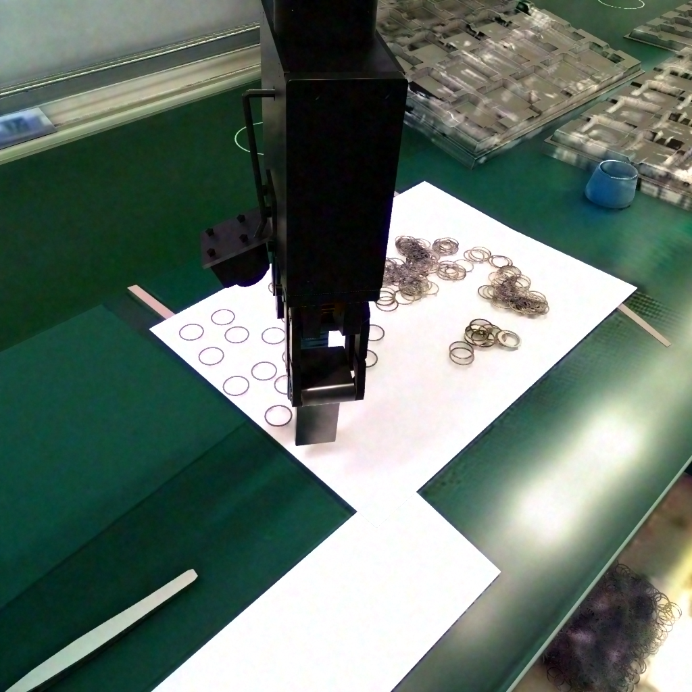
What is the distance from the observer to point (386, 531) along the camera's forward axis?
350 mm

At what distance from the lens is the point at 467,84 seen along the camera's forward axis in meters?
0.719

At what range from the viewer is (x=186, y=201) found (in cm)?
58.5

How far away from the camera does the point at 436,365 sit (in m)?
0.442

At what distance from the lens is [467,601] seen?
323 millimetres

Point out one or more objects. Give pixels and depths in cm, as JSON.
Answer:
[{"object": "rings", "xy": [586, 663], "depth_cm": 63.9}, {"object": "white paper sheet", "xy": [386, 465], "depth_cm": 38.0}, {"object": "tweezers", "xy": [38, 676], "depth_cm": 28.6}]

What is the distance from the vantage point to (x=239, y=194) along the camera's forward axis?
0.597 metres

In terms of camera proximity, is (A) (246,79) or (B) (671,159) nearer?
(B) (671,159)

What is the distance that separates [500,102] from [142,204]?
406 millimetres

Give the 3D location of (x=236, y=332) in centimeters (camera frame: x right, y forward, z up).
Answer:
(-8.0, 45.9, 1.0)

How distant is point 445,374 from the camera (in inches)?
17.16

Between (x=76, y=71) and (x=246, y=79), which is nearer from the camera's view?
(x=76, y=71)

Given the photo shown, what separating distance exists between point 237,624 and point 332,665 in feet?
0.167

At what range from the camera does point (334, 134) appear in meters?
0.212

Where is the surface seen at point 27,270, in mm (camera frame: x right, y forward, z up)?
(-256, 506, 60)

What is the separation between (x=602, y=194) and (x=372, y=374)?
0.320 metres

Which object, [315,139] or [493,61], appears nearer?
[315,139]

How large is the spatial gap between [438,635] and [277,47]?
27.1cm
